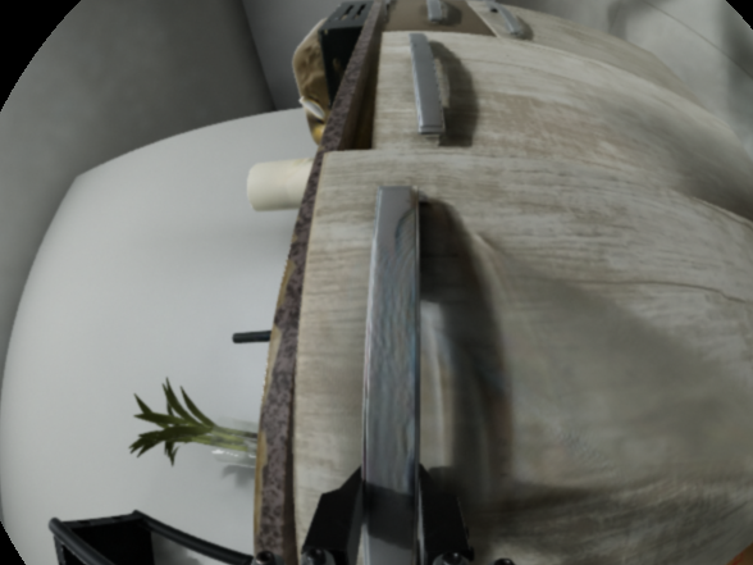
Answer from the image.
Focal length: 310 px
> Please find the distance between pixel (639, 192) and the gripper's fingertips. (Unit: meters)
0.254 meters.
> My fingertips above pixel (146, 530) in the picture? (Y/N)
Y.
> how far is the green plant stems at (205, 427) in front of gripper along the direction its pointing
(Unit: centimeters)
26.9 centimeters.
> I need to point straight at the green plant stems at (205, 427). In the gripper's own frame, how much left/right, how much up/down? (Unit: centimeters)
31.5 centimeters to the left and 14.2 centimeters down.
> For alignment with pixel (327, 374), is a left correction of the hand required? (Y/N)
Y.
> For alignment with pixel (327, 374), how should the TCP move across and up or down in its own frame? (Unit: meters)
0.031 meters to the left and 0.037 meters up.
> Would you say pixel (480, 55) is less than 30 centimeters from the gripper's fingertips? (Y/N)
N.
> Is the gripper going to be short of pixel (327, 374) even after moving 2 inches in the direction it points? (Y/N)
N.
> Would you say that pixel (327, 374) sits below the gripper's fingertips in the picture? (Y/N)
N.
